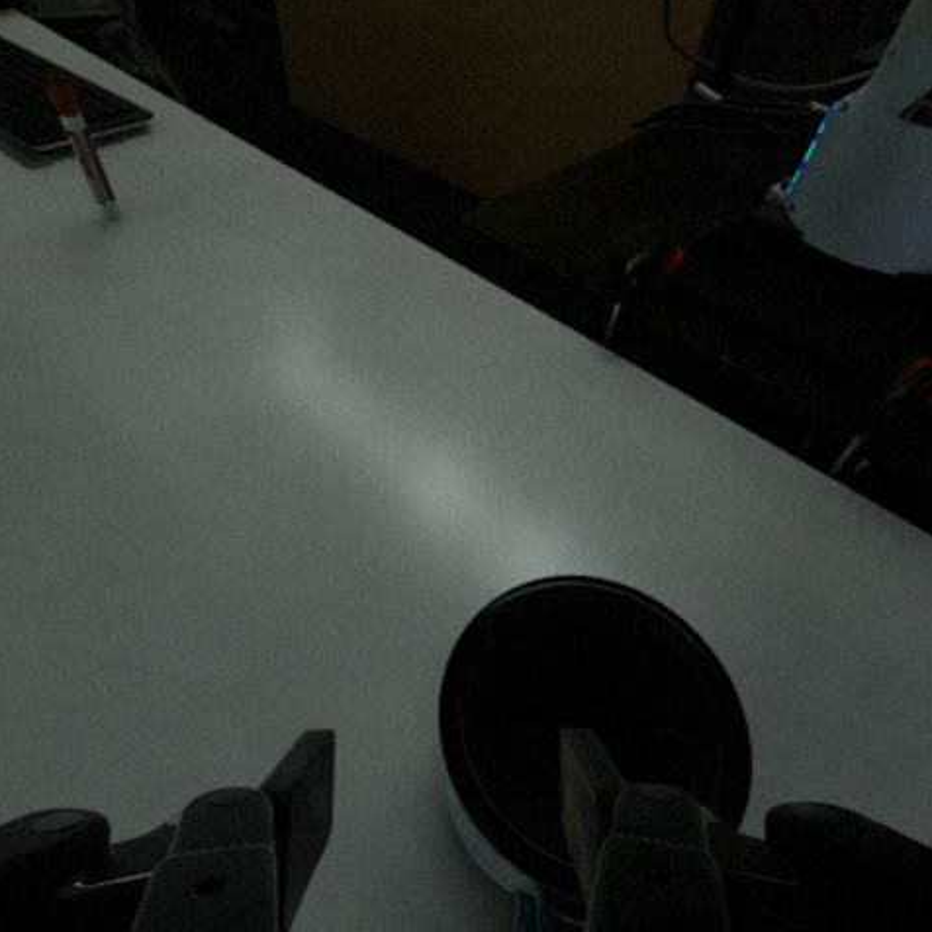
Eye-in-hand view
In the gripper's forward direction, the gap from the tips to point (504, 772) measures 13.4 centimeters.
Centering the tool tip on point (774, 752) calls for a sideways translation of 15.0 centimeters to the right.
The gap between the jaw tips and point (349, 909) is about 15.6 centimeters.
Taken left-right from the claw, point (504, 772) is located 2.1 centimeters to the right.
The axial distance from the jaws to point (774, 752) is 15.8 centimeters.
